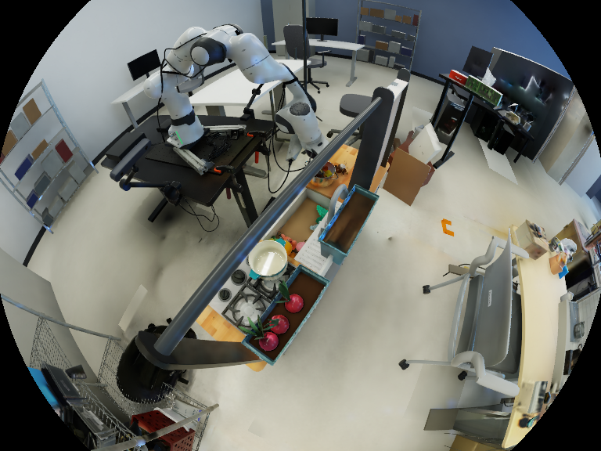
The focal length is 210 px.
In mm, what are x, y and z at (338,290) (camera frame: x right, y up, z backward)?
(234, -402, -1251)

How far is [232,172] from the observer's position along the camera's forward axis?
2.573 feet

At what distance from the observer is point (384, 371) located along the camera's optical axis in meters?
0.957

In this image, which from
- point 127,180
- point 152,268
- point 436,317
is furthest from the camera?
point 152,268

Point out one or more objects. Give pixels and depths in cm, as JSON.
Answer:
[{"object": "tap spout", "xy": [340, 190], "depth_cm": 64.2}, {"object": "white pot", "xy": [264, 258], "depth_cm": 71.6}, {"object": "radish", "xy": [268, 344], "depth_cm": 44.9}, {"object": "blue planter", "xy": [343, 223], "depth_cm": 66.1}]

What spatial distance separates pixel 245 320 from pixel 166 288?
1009 mm

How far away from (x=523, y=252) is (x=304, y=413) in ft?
4.689

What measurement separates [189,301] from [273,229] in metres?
0.675

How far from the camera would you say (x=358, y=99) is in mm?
1697

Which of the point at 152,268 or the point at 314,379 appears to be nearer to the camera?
the point at 314,379

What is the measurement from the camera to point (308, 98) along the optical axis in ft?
2.291

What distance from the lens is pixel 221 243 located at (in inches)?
57.10

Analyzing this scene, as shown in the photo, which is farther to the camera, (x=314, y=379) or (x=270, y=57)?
(x=314, y=379)

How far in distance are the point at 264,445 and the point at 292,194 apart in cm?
137.0

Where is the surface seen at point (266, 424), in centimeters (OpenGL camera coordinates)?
(-19.0, -111.0, -80.2)

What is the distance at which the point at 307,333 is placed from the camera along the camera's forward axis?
111.2 centimetres

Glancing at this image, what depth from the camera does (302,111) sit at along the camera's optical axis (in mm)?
622

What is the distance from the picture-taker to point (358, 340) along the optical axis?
1.077 m
